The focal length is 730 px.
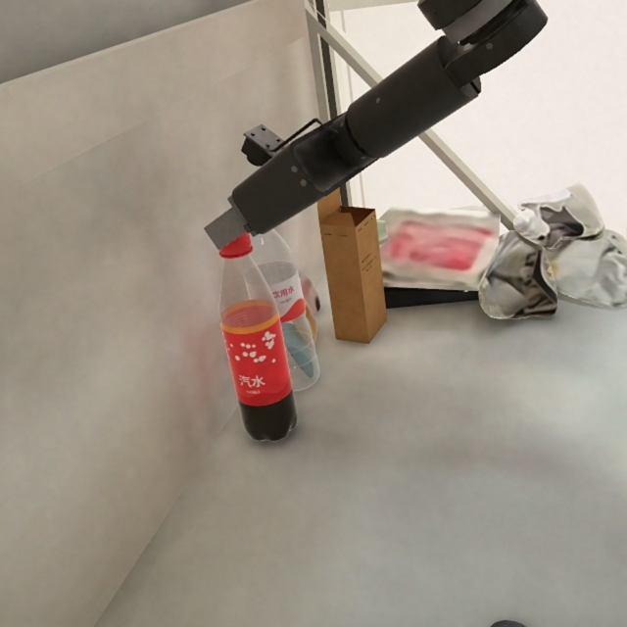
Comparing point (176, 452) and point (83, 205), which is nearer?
point (83, 205)

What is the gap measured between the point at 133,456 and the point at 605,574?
395mm

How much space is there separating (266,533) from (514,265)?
51.2cm

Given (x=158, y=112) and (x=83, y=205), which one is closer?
(x=83, y=205)

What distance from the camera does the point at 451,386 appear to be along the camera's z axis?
811 mm

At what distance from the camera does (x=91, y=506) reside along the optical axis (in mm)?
578

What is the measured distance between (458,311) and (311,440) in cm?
31.1

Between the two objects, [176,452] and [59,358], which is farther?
[176,452]

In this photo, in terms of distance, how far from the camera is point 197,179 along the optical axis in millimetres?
732

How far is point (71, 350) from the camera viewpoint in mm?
550

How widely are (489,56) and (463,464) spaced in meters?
0.386

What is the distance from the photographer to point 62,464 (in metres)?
0.543

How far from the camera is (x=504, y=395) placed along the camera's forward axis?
30.80 inches

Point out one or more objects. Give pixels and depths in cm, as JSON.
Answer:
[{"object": "cardboard box", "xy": [355, 261], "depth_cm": 86.7}, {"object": "flat pack", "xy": [431, 237], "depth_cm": 104.5}, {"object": "crumpled bag", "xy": [559, 210], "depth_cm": 103.4}, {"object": "cola bottle", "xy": [255, 309], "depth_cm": 69.0}]

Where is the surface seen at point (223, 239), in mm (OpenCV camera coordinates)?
(-78, -65, 637)

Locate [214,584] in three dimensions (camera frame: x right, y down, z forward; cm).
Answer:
(-8.3, 22.5, 60.5)

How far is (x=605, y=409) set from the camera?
0.736 m

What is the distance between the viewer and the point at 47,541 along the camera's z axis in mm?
529
